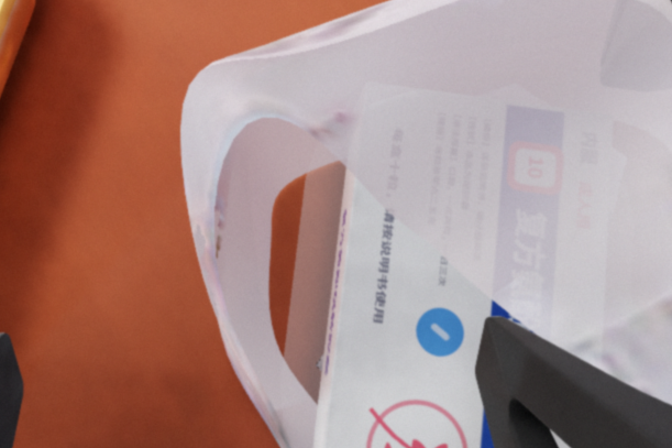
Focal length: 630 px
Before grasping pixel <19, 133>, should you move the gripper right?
No.
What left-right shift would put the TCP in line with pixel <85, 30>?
Left: 52mm.
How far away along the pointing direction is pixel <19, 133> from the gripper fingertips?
102mm.
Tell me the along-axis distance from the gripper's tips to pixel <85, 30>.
124mm.
